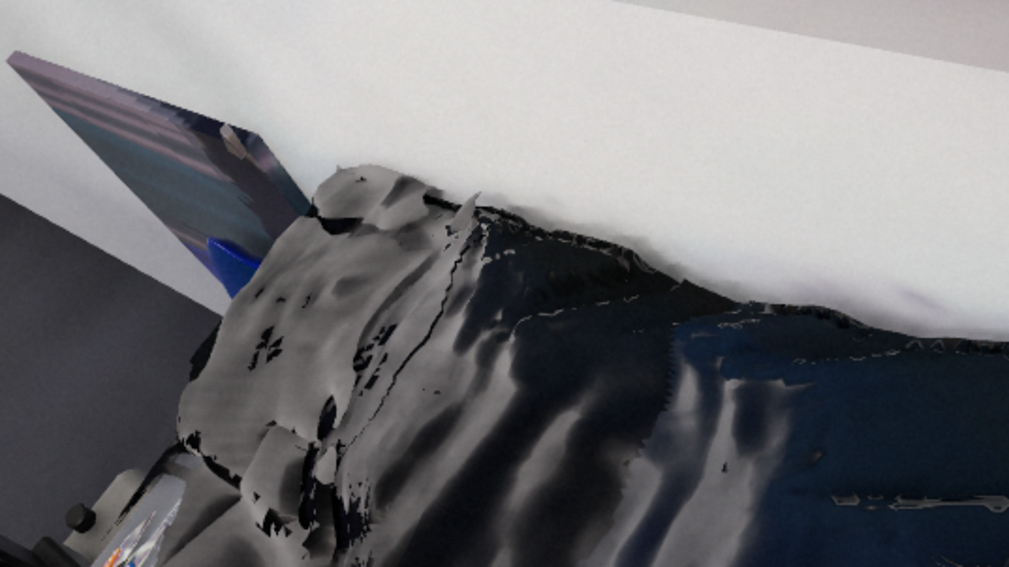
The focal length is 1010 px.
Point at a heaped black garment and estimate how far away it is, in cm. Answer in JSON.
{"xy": [314, 288], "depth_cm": 74.9}
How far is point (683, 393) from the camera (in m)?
0.519
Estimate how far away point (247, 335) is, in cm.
77.2
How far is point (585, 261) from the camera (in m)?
0.613
